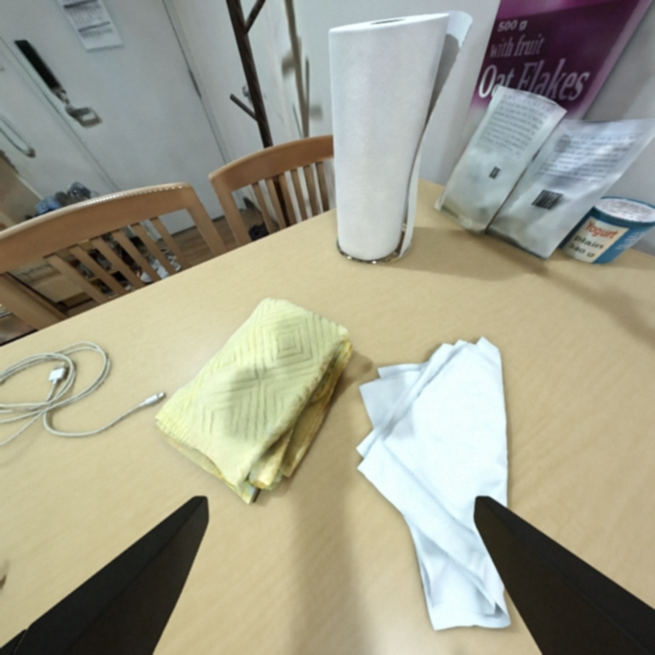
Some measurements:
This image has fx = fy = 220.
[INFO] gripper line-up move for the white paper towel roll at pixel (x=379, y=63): right 5.2 centimetres; up 32.2 centimetres
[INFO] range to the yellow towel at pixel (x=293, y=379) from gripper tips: 20.1 centimetres
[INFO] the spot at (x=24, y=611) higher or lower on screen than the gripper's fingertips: lower
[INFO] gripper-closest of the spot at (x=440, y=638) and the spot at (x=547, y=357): the spot at (x=440, y=638)
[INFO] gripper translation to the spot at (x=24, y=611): left 27.5 centimetres; down 20.6 centimetres; forward 9.8 centimetres
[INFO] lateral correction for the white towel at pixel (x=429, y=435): right
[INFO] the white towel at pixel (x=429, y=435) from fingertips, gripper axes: right 10.6 centimetres; down 7.7 centimetres; forward 15.6 centimetres
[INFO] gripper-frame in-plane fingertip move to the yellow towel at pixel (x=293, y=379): left 4.6 centimetres; down 2.7 centimetres
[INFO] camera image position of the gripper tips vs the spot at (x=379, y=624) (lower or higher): higher
